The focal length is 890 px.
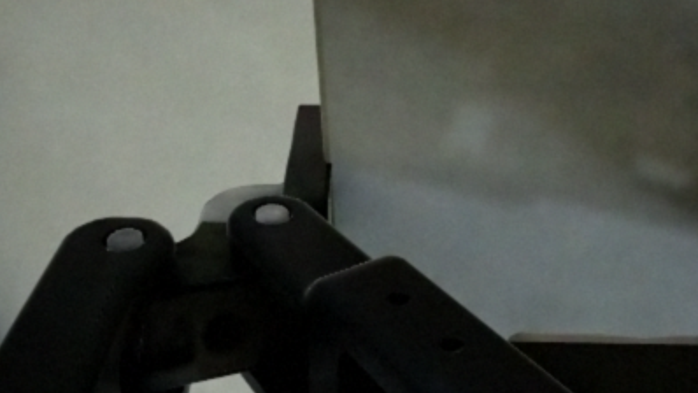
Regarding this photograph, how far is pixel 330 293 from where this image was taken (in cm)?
9.7

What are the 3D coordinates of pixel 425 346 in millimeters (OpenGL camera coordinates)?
(8, -15, -88)

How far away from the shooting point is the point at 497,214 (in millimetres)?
143

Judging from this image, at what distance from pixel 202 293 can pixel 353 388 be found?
2.5cm

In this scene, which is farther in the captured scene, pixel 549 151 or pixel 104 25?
pixel 104 25

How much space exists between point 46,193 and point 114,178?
34 millimetres

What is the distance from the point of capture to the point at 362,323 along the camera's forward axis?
0.092 metres

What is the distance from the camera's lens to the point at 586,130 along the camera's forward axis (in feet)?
0.426

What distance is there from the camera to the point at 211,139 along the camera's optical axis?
371mm

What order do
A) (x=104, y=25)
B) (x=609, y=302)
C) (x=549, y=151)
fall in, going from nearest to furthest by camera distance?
1. (x=549, y=151)
2. (x=609, y=302)
3. (x=104, y=25)

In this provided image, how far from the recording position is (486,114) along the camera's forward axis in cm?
12.9

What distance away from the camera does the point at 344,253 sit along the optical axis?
110 millimetres

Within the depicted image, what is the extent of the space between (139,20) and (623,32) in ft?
0.811

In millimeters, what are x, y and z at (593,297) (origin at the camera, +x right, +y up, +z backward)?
(43, -18, -155)

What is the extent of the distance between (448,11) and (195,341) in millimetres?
55

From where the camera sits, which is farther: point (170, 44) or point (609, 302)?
point (170, 44)

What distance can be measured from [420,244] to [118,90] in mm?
237

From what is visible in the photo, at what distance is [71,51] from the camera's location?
1.128ft

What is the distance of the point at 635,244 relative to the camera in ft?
0.479

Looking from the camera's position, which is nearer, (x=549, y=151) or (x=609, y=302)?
(x=549, y=151)

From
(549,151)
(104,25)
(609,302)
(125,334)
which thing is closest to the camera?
(125,334)

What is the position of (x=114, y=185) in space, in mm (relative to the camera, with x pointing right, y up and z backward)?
(-102, 5, -391)

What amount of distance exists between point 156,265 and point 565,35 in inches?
2.41
